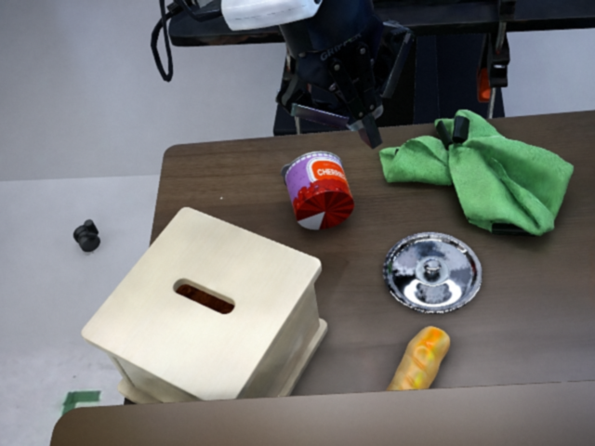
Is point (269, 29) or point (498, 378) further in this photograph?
point (269, 29)

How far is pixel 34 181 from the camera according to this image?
1856 millimetres

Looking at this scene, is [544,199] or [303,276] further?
[544,199]

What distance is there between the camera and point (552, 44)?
1969mm

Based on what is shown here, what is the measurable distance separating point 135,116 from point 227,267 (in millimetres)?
1502

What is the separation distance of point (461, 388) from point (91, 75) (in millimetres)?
1911

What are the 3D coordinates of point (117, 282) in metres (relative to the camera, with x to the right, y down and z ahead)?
(-0.427, 0.140, 1.609)

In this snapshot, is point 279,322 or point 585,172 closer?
point 279,322

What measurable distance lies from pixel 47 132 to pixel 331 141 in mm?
1406

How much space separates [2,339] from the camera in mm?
1544

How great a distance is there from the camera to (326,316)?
66.5 cm

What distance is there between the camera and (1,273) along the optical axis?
1666 mm

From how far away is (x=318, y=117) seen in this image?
563mm

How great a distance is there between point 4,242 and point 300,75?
1.415 metres

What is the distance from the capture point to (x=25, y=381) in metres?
1.469

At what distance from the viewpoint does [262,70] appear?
2046 mm

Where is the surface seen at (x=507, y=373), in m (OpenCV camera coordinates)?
(0.189, 0.136, 0.609)

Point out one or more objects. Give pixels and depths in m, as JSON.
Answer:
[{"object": "wooden box", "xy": [267, 301], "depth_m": 0.552}, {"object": "purple red can", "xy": [320, 200], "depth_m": 0.691}, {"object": "silver pot lid", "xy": [447, 277], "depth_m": 0.675}, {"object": "green cloth", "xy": [486, 189], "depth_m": 0.707}, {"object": "yellow bread roll", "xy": [415, 361], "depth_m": 0.601}]
